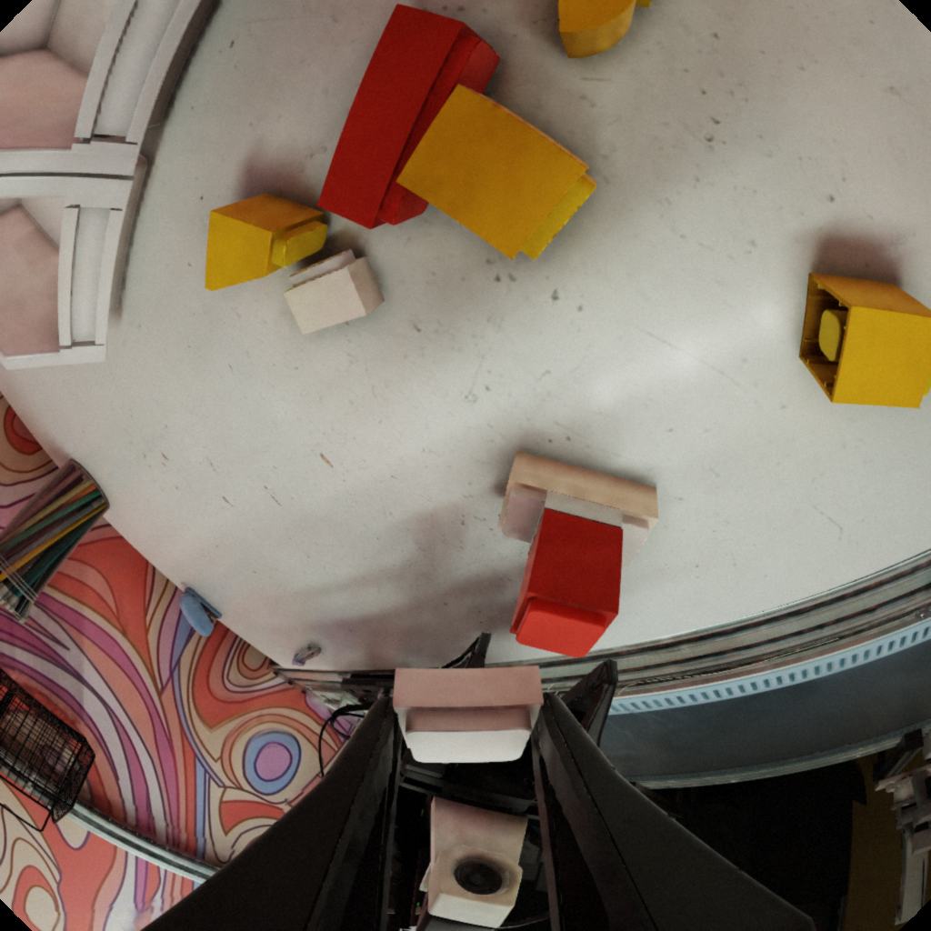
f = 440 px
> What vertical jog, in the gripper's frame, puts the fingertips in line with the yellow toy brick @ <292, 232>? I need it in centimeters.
up by 11.5cm
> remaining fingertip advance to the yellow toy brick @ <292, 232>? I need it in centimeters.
about 7.9cm
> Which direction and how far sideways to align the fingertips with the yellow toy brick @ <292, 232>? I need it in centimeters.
left by 5.7cm
